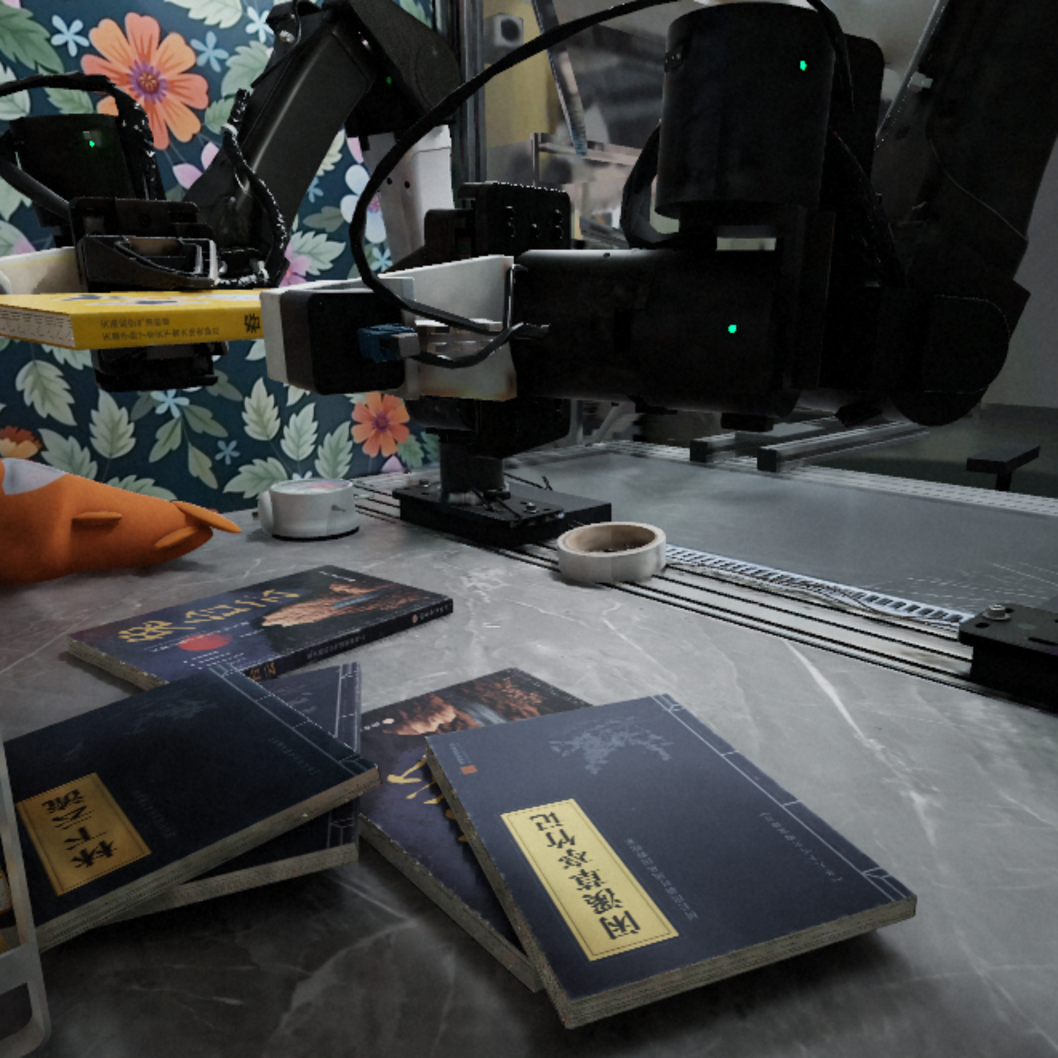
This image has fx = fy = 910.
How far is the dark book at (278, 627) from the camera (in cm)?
60.7
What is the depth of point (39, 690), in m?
0.536
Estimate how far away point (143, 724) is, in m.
0.442
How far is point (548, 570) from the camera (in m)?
0.779
